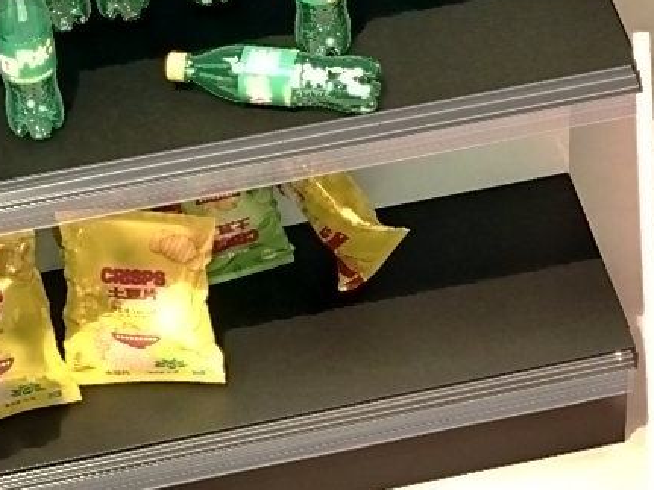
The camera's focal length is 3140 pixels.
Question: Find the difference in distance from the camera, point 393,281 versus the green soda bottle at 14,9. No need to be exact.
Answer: roughly 0.6 m

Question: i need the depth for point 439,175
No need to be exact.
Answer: roughly 3.9 m

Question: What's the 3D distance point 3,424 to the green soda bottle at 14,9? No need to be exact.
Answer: roughly 0.6 m

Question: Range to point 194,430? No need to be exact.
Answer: roughly 3.7 m

